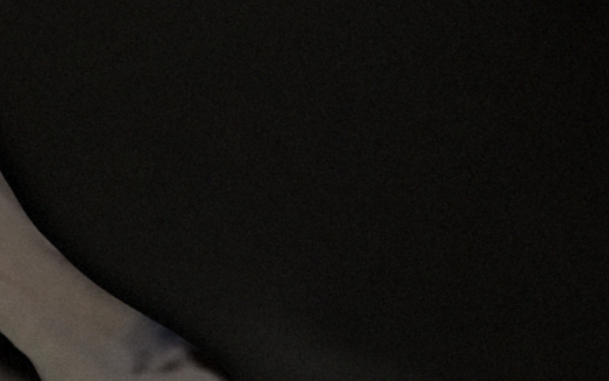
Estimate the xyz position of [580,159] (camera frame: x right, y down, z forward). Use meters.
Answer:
(0.041, -0.005, 0.146)

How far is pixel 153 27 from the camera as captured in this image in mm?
138

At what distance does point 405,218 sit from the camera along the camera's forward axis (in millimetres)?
153

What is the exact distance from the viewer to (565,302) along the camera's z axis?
160mm

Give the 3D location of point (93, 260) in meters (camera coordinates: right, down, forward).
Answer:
(-0.034, 0.011, 0.159)

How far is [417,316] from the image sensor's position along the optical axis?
0.163 meters

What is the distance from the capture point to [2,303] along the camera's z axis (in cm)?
15.2

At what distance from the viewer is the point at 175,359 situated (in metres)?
0.164

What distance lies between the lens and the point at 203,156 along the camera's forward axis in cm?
14.8

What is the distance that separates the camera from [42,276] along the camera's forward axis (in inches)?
6.07

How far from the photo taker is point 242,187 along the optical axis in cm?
15.1

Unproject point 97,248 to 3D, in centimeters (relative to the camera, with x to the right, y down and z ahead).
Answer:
(-3.3, 0.9, 15.8)

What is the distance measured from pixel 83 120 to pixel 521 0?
6.5cm
